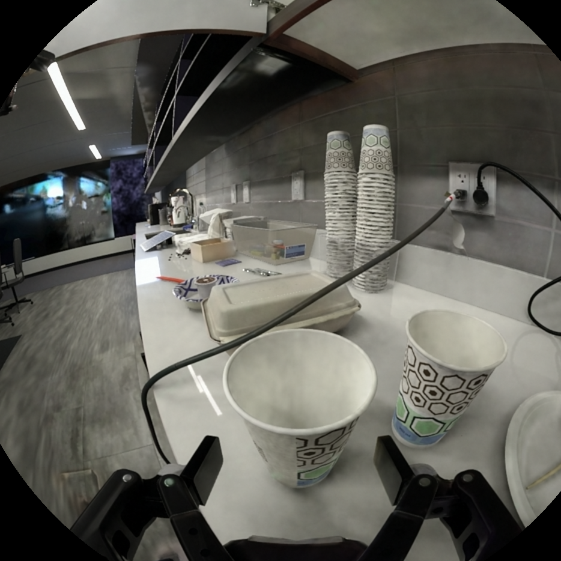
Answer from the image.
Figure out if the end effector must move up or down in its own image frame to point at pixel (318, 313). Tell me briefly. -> Up.
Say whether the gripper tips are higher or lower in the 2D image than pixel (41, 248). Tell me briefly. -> The gripper tips are lower in the 2D image.
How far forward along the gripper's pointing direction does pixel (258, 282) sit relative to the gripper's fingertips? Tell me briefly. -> Roughly 26.7 cm ahead of the tips.
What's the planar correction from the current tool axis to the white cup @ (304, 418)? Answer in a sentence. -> Go 0.7 cm right and 2.9 cm down.
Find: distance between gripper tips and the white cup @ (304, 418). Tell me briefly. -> Close to 7.6 cm.
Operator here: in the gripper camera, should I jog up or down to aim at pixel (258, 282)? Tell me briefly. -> In the picture, up.
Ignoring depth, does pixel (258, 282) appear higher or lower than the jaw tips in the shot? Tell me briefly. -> Pixel (258, 282) is higher in the shot.
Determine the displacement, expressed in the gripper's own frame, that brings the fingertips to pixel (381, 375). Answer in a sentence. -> Shift 10.7 cm right, 2.4 cm down and 15.3 cm forward.
